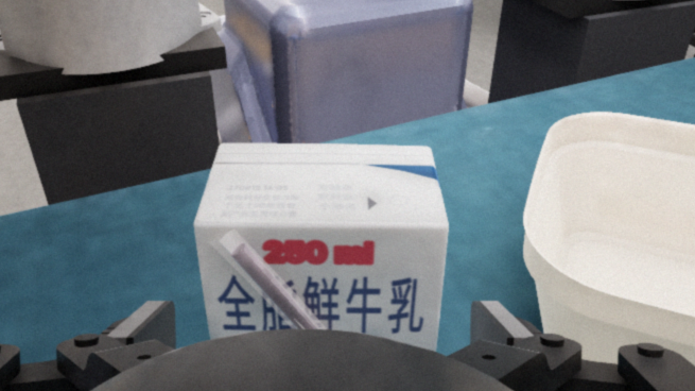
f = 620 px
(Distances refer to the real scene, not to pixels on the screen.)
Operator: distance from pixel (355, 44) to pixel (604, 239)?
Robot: roughly 315 millimeters
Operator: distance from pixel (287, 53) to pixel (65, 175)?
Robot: roughly 209 millimeters
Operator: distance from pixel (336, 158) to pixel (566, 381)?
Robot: roughly 82 millimeters
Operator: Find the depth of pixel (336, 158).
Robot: roughly 176 millimeters
